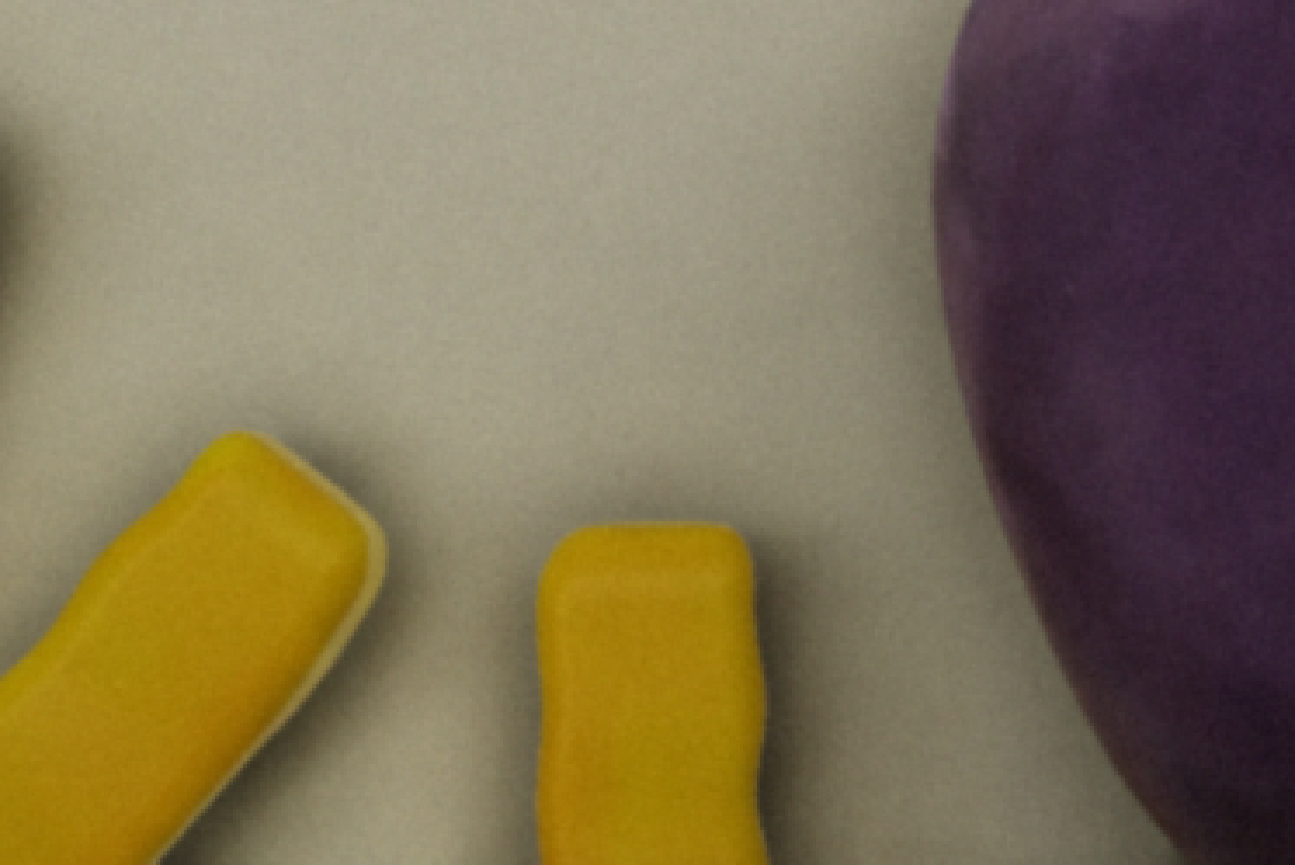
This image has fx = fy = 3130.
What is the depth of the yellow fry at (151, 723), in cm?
15.8
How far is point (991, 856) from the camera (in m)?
0.18
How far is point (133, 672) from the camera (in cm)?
16.4
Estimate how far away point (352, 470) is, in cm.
17.7
